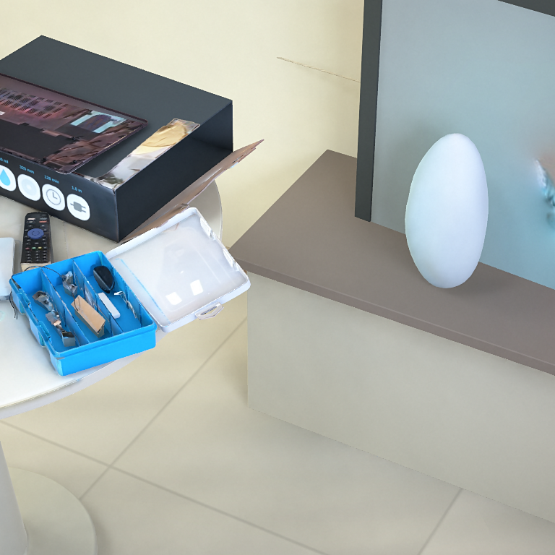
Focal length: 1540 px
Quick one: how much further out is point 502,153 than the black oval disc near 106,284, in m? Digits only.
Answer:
0.60
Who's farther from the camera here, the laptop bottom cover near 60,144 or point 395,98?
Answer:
point 395,98
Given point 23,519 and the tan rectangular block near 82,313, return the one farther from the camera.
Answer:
point 23,519
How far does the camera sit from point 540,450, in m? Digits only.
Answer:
3.15
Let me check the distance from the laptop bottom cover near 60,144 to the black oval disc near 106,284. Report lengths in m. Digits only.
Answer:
0.29
